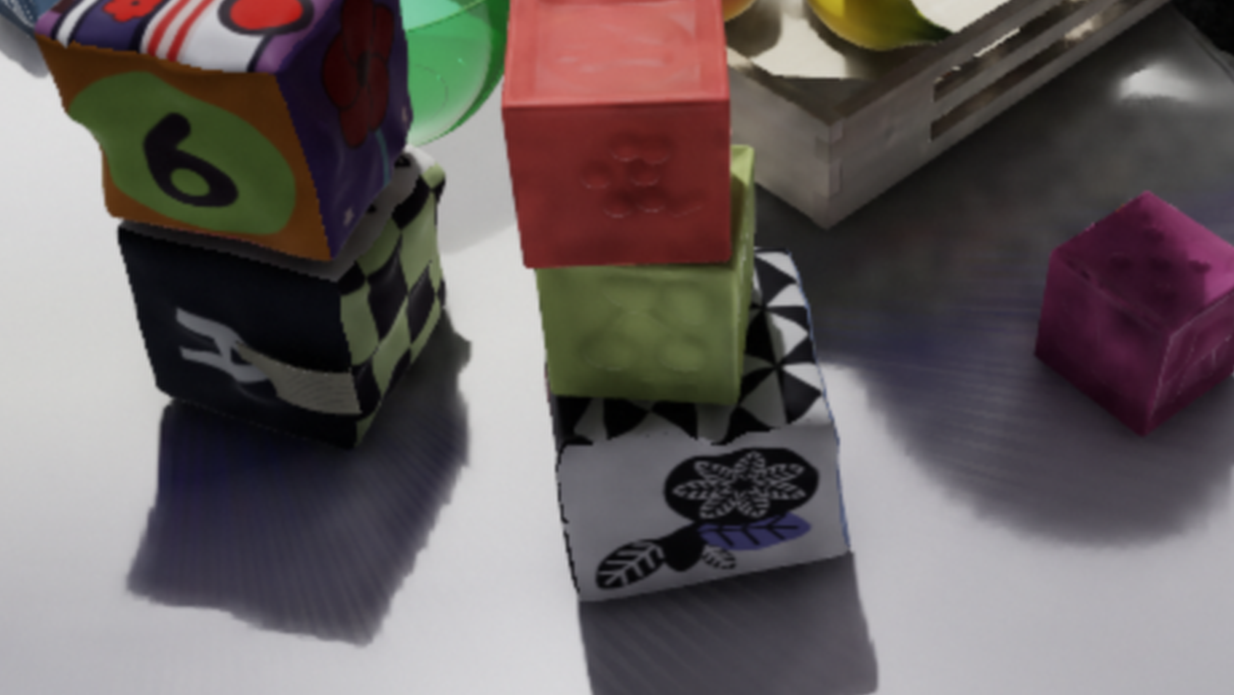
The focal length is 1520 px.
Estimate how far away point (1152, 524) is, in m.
0.514
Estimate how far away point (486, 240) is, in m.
0.610
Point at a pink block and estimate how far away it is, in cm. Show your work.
Position in the image: (1125, 299)
Edges: (1082, 391), (1205, 228)
Size in pixels = sqrt((1205 - 1082)^2 + (391 - 228)^2) = 204 px
Actual size: about 7.3 cm
Depth = focal length * actual size / size in pixels = 1520 * 7.3 / 204 = 54.4 cm
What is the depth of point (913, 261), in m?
0.607
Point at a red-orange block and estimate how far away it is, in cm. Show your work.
Position in the image: (626, 100)
Edges: (504, 127), (729, 120)
Size in pixels = sqrt((729 - 504)^2 + (127 - 120)^2) = 225 px
Actual size: about 5.4 cm
Depth = focal length * actual size / size in pixels = 1520 * 5.4 / 225 = 36.5 cm
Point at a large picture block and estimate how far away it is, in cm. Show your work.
Position in the image: (207, 30)
Edges: (40, 53), (410, 102)
Size in pixels = sqrt((410 - 40)^2 + (102 - 53)^2) = 373 px
Actual size: about 11.2 cm
Depth = focal length * actual size / size in pixels = 1520 * 11.2 / 373 = 45.6 cm
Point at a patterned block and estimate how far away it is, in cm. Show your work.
Position in the image: (739, 481)
Edges: (555, 448), (826, 396)
Size in pixels = sqrt((826 - 555)^2 + (448 - 396)^2) = 276 px
Actual size: about 7.9 cm
Depth = focal length * actual size / size in pixels = 1520 * 7.9 / 276 = 43.5 cm
